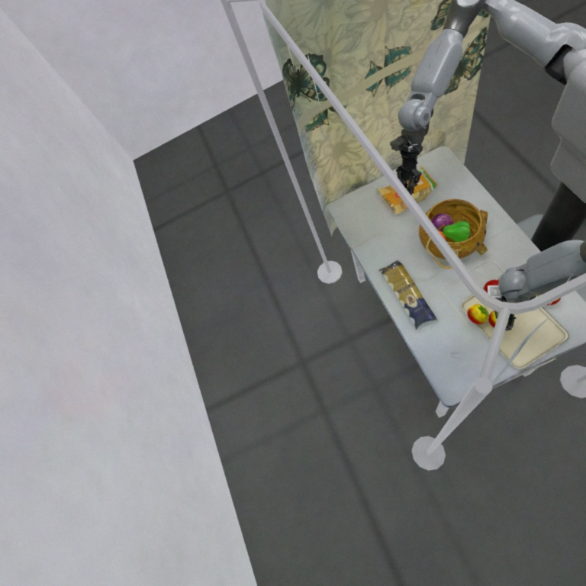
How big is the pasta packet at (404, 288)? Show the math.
Actual size ≈ 27.8 cm
Endpoints: (389, 264), (425, 322)
Size in pixels = √((425 - 389)² + (322 - 264)²) = 68 px
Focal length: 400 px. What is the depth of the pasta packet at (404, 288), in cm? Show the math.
Depth = focal length × actual size / size in pixels = 400 × 27.8 / 68 = 163.5 cm
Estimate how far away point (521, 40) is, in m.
1.149
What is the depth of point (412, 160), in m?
1.374
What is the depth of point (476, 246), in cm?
148.3
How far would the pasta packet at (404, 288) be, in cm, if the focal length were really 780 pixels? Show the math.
Depth = focal length × actual size / size in pixels = 780 × 27.8 / 68 = 318.9 cm
